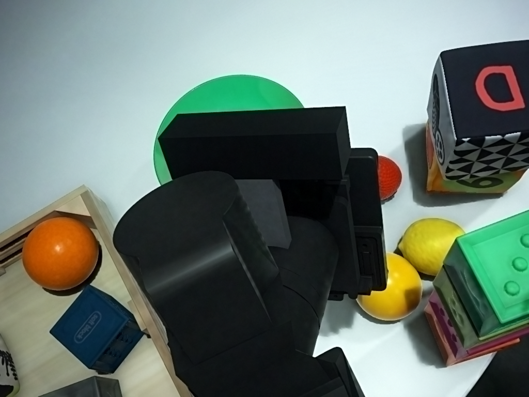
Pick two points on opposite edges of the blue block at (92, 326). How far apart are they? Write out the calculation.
Real size ~ 7.4 cm
Opposite edges: (69, 307), (127, 355)
Apparent size = sqrt((127 - 69)**2 + (355 - 307)**2) = 75 px
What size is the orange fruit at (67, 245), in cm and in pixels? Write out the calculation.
Real size ~ 7.0 cm
Opposite edges: (33, 280), (87, 226)
Apparent size = sqrt((87 - 33)**2 + (280 - 226)**2) = 76 px
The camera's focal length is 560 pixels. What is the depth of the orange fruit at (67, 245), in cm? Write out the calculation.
Distance = focal length * real size / apparent size = 560 * 7.0 / 76 = 51.6 cm
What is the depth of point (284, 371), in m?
0.24
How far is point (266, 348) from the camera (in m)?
0.22
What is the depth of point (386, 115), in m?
0.60
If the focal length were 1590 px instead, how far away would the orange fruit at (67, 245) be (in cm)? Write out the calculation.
Distance = focal length * real size / apparent size = 1590 * 7.0 / 76 = 146.4 cm
